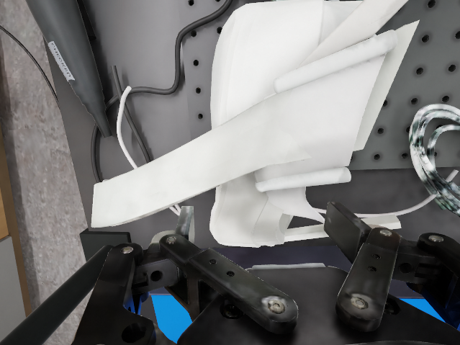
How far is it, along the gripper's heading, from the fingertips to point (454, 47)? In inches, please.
3.4 inches.
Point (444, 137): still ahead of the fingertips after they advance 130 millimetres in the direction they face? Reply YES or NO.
NO.
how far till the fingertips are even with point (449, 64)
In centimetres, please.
8.5 centimetres.
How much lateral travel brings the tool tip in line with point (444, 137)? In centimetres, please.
19.2 centimetres to the right.
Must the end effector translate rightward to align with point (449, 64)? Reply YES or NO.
YES.
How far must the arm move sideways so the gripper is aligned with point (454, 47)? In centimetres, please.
18.0 centimetres to the right.
